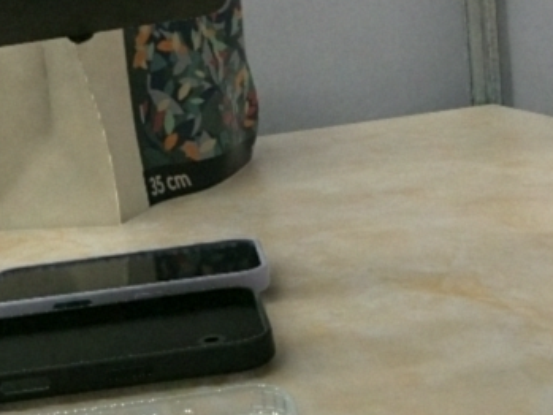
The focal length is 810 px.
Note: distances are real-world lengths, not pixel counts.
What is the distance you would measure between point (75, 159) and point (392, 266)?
301mm

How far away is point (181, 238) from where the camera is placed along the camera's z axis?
20.78 inches

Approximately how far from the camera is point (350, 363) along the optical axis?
320mm

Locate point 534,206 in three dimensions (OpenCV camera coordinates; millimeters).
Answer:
(152, -1, 514)

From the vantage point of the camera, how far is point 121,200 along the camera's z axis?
59.3cm

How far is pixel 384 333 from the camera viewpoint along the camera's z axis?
0.34m

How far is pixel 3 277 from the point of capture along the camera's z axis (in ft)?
1.44

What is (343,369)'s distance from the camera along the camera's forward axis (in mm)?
315

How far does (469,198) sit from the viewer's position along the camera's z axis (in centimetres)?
54.9

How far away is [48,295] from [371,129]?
0.55 metres

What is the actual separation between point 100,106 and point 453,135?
0.35m

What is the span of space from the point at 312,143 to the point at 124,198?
29.4 centimetres

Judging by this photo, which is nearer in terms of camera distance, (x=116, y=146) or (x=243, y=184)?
(x=116, y=146)

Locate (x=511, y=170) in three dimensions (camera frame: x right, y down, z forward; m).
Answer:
(0.167, -0.028, 0.618)

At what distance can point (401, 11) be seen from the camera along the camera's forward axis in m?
1.00
